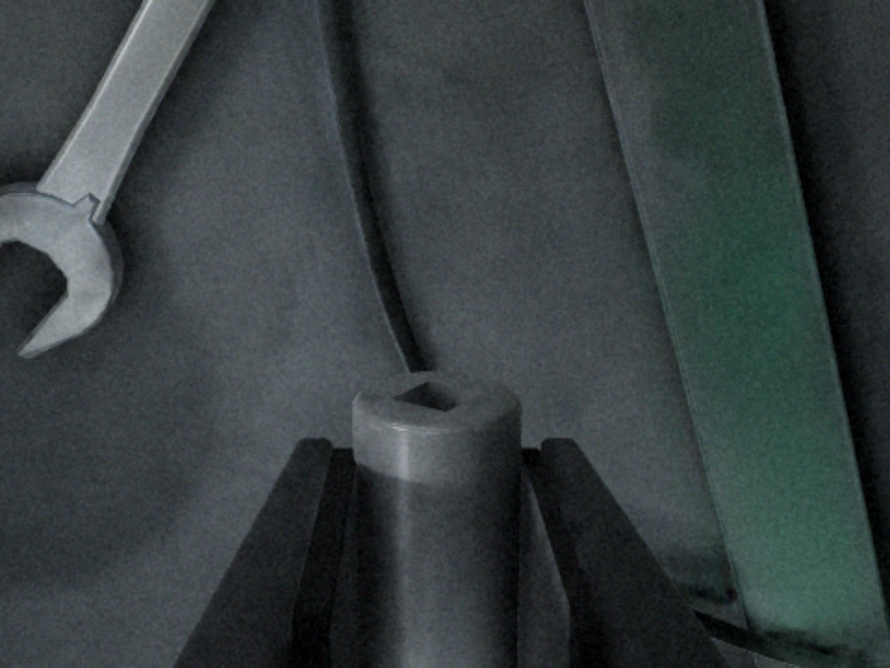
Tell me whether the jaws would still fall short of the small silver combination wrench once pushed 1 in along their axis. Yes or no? yes
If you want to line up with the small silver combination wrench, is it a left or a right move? left
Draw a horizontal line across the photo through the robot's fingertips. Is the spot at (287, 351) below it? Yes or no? no
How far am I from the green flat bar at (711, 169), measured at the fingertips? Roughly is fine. 3 in
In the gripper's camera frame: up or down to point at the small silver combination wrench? up
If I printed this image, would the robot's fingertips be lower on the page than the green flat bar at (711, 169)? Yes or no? yes
